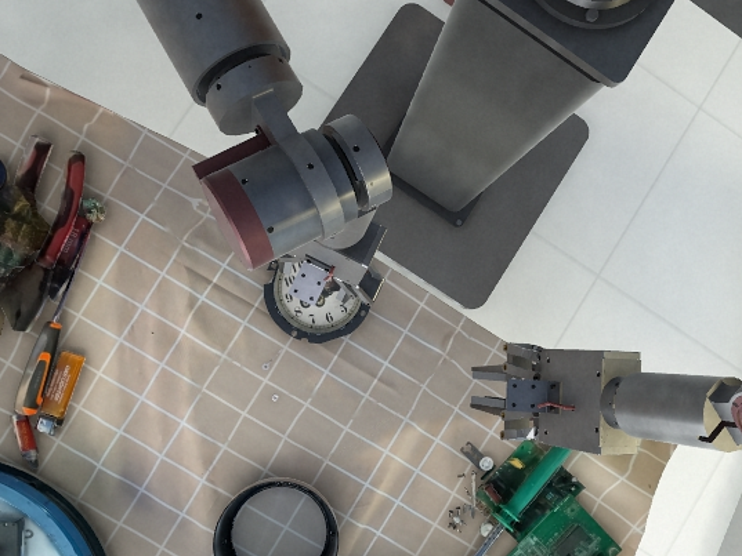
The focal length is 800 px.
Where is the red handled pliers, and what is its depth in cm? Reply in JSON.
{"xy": [24, 300], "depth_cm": 86.1}
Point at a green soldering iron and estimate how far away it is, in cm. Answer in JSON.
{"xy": [524, 490], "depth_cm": 93.9}
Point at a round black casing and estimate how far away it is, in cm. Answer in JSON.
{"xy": [282, 523], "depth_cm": 91.2}
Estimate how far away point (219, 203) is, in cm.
48.1
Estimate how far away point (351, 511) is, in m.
0.928
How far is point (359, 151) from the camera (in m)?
0.507
